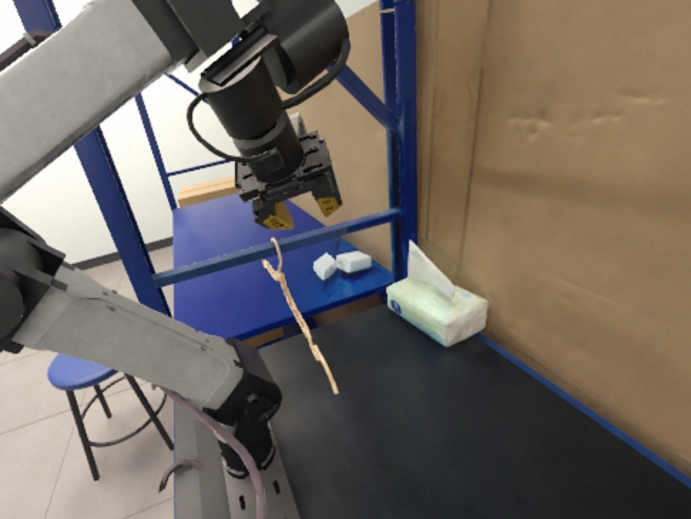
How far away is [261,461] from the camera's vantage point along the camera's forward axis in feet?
1.27

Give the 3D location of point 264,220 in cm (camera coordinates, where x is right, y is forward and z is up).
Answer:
(-9.5, 34.9, 4.5)

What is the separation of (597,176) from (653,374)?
0.22m

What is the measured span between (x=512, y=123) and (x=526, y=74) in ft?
0.19

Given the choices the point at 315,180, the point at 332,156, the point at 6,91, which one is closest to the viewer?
the point at 6,91

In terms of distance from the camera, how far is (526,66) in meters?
0.47

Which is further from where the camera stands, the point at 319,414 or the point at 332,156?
the point at 332,156

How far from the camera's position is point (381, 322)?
0.64 metres

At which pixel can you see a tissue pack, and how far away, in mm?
(445, 322), 558 mm

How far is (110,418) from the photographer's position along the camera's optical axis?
1.29 meters

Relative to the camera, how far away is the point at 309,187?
0.32m

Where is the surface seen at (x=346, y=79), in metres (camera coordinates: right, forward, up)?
(-0.006, 0.498, 0.277)

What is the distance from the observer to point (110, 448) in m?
1.17

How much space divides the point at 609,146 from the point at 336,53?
1.043 ft

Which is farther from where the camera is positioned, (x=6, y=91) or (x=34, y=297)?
(x=34, y=297)

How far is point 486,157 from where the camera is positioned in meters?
0.55

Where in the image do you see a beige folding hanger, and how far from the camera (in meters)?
(281, 277), 0.585 meters

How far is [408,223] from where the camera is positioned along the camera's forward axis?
2.155ft

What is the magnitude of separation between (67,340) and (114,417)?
148.9 cm
